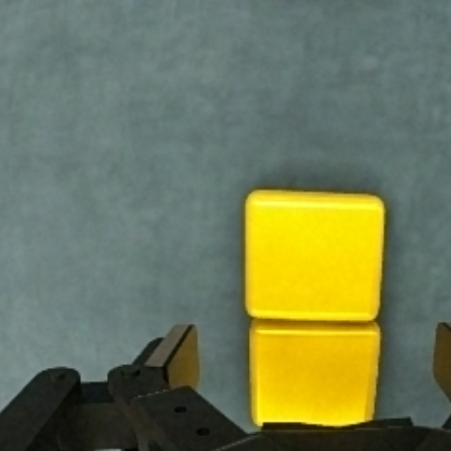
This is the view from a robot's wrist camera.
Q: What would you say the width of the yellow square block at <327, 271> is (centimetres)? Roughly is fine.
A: Just about 7 cm.
